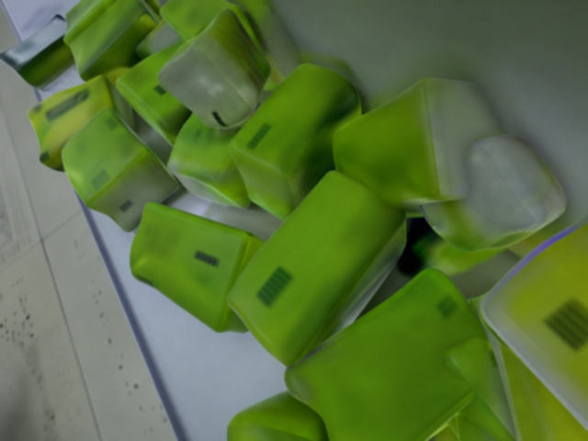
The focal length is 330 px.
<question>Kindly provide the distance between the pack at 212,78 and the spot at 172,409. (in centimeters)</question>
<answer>25.4</answer>
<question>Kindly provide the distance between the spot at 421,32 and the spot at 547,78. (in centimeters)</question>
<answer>6.6</answer>
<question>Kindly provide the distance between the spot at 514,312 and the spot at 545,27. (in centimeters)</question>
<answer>10.8</answer>
